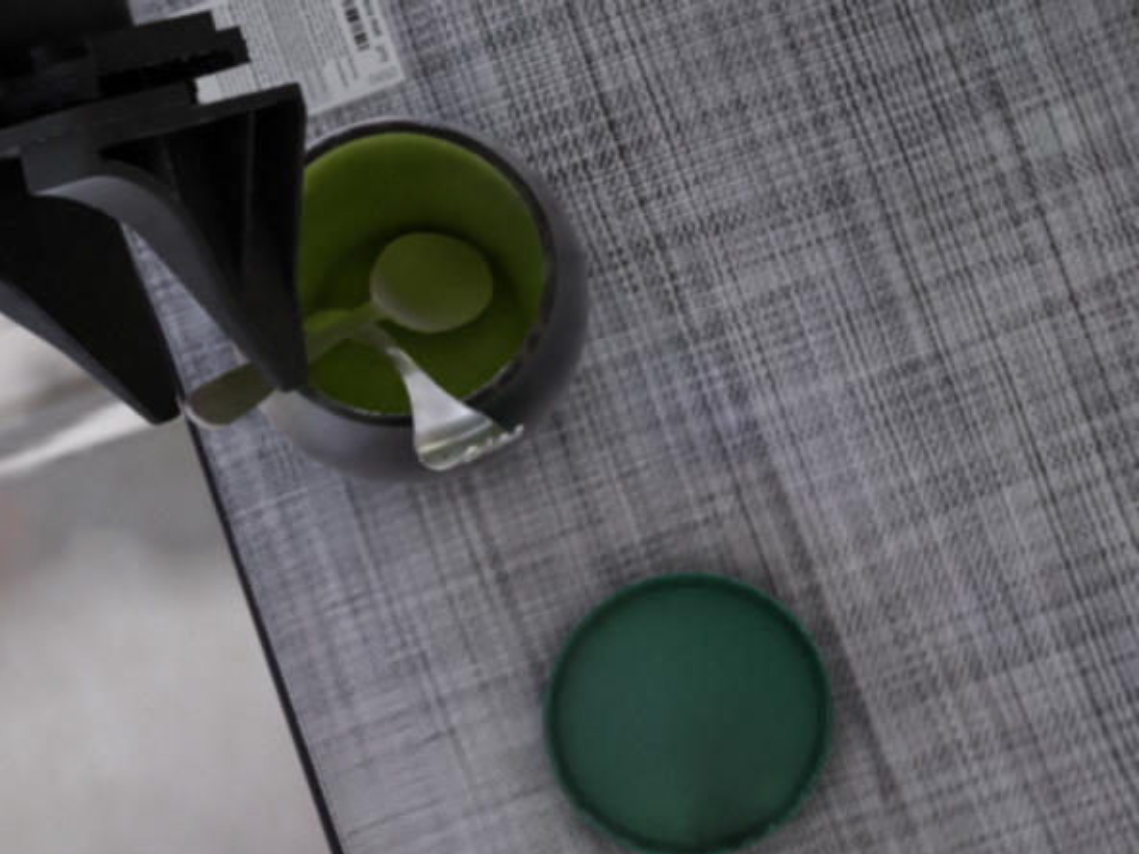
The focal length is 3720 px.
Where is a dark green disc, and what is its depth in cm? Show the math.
Position in the image: (695, 764)
Opposite edges: (542, 716), (833, 716)
Span in the image = 833 - 542 = 291 px
Physical span ≈ 8.8 cm
Distance = focal length * physical span / span in the image = 3720 * 8.8 / 291 = 112.5 cm
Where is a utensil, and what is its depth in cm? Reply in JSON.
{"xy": [443, 266], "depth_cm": 112.2}
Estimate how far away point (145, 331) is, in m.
1.011
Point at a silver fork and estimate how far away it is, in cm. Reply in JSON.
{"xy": [435, 445], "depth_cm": 100.9}
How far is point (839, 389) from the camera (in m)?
1.131
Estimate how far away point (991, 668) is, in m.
1.122
